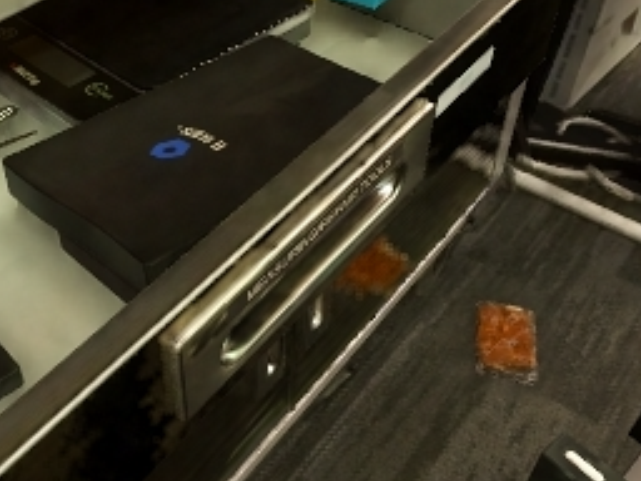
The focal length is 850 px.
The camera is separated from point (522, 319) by 1.47m.
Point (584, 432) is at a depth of 1.34m.
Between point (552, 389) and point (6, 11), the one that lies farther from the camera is point (552, 389).
